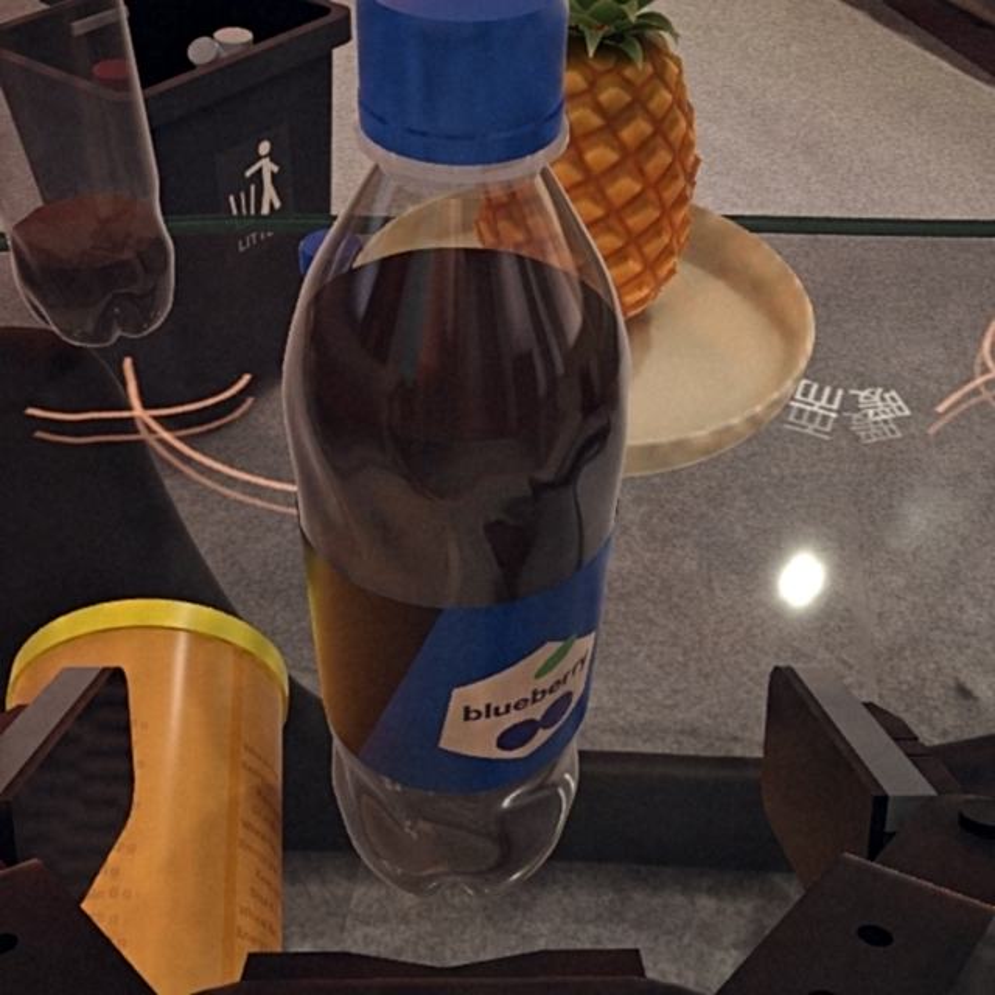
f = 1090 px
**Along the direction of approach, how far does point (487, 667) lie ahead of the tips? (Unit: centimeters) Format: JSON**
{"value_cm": 5.4}

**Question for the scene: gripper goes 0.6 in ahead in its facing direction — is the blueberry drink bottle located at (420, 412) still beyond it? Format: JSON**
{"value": true}

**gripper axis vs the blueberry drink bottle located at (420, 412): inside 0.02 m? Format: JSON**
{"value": false}

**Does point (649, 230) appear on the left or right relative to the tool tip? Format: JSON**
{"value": "right"}

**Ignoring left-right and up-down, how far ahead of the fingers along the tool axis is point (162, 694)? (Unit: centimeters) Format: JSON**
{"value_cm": 9.7}

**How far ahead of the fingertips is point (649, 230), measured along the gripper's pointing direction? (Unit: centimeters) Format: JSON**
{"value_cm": 29.8}

